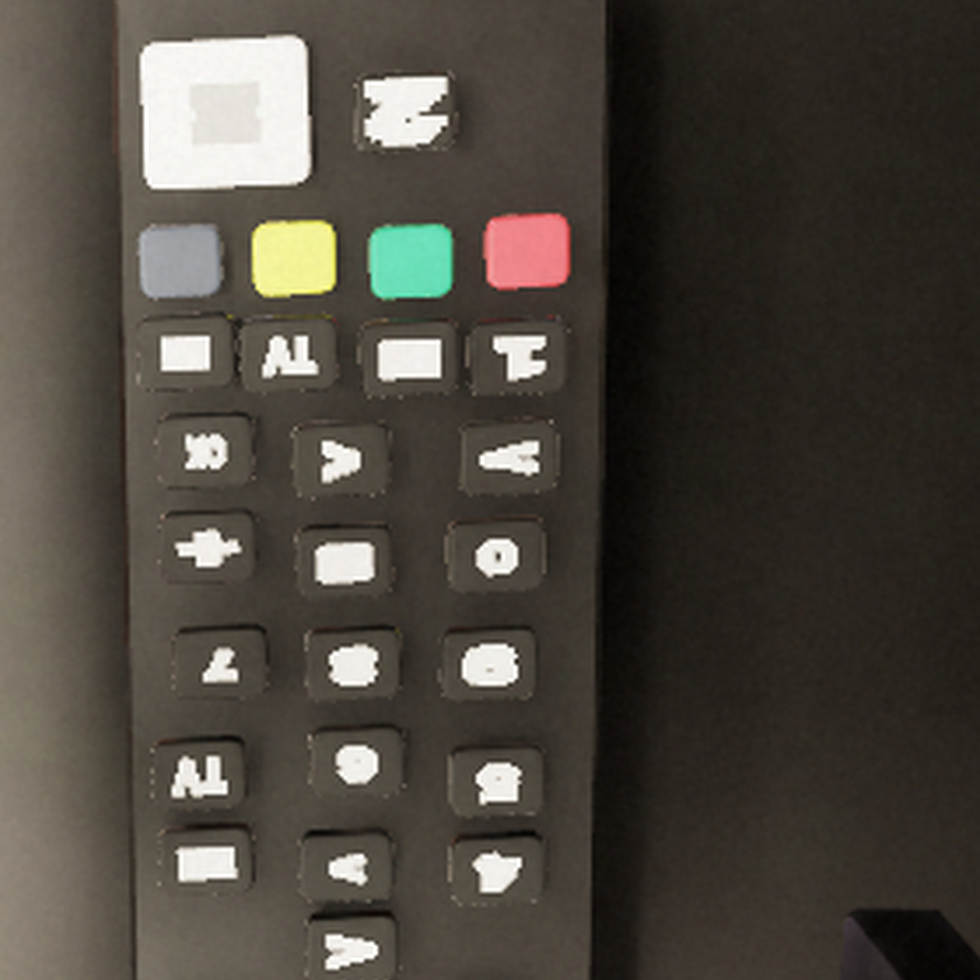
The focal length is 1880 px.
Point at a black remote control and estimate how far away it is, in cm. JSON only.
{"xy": [421, 442], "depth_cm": 16.5}
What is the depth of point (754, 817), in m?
0.188
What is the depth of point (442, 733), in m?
0.170
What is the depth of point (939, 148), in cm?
17.7
